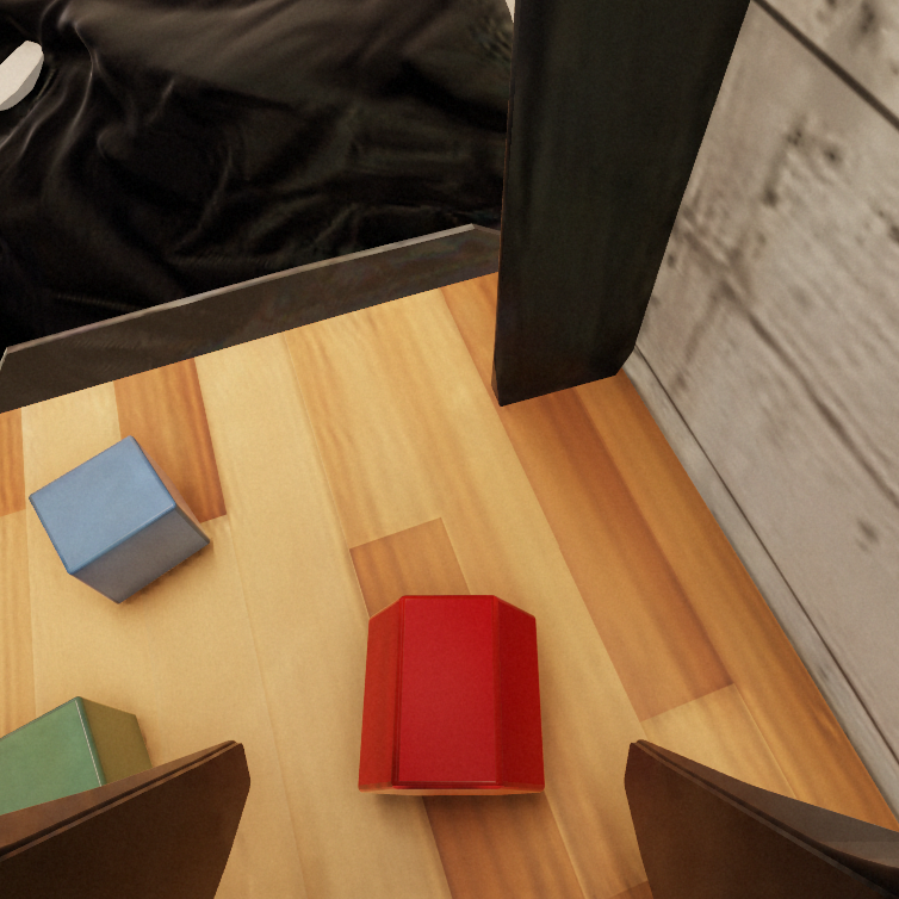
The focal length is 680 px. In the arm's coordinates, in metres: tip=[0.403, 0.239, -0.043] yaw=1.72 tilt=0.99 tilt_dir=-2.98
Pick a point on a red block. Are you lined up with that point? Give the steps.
Red block: pixel (428, 667)
Going straight down, the gripper lands at: (441, 766)
Offset right in the picture ≈ -0.002 m
Offset up in the picture ≈ 0.020 m
Picture right, in the arm's axes = (cos(yaw), sin(yaw)) = (cos(1.72), sin(1.72)) = (-0.149, 0.989)
Picture up, in the arm's axes = (-sin(yaw), cos(yaw)) = (-0.989, -0.149)
Move = offset right * picture right + offset up * picture up = -0.002 * (-0.149, 0.989) + 0.020 * (-0.989, -0.149) = (-0.019, -0.005) m
Target = tip + move = (0.403, 0.239) + (-0.019, -0.005) = (0.384, 0.234) m
Length of the move = sqrt((-0.019)^2 + (-0.005)^2) = 0.01965 m
Lined up (within 0.02 m)? 0.01965 < 0.02, so yes
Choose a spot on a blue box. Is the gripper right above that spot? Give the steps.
Blue box: pixel (100, 509)
Going straight down, the gripper lands at: (441, 766)
Offset right in the picture ≈ -0.090 m
Offset up in the picture ≈ 0.061 m
Picture right, in the arm's axes = (cos(yaw), sin(yaw)) = (cos(1.72), sin(1.72)) = (-0.149, 0.989)
Picture up, in the arm's axes = (-sin(yaw), cos(yaw)) = (-0.989, -0.149)
Move = offset right * picture right + offset up * picture up = -0.090 * (-0.149, 0.989) + 0.061 * (-0.989, -0.149) = (-0.047, -0.098) m
Target = tip + move = (0.403, 0.239) + (-0.047, -0.098) = (0.356, 0.141) m
Length of the move = sqrt((-0.047)^2 + (-0.098)^2) = 0.109 m
Lined up (within 0.02 m)? 0.109 >= 0.02, so no
